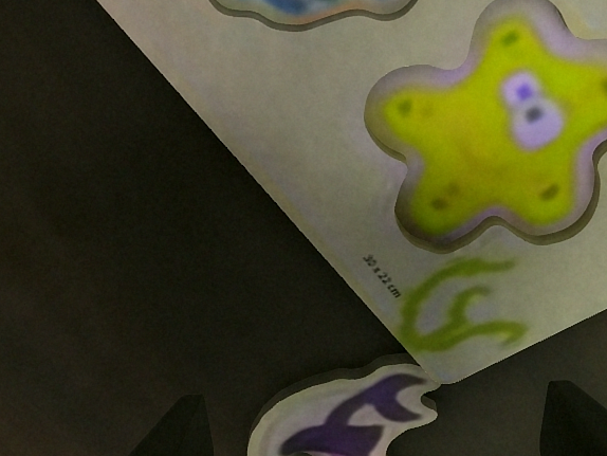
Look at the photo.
- So how far away from us is the spot at <170, 7> in this picture, in mm?
- 122 millimeters
- Which one is less deep in the scene, the spot at <474, 107> or the spot at <525, 340>?
- The spot at <474, 107>
- does the spot at <283, 59> sit closer to the lens than the spot at <310, 262> does
Yes or no?
- Yes
- Compute the depth of the spot at <4, 168> in camera coordinates. In mm, please.
- 146 millimeters
